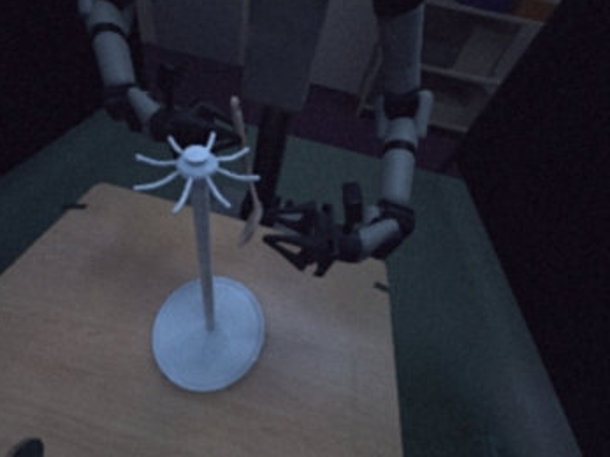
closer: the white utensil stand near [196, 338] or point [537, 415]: The white utensil stand near [196, 338]
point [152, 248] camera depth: 64 cm
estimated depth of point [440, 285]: 158 cm
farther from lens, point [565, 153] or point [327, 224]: Point [565, 153]
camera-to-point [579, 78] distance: 130 cm
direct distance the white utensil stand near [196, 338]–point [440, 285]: 135 cm
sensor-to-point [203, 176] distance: 24 cm
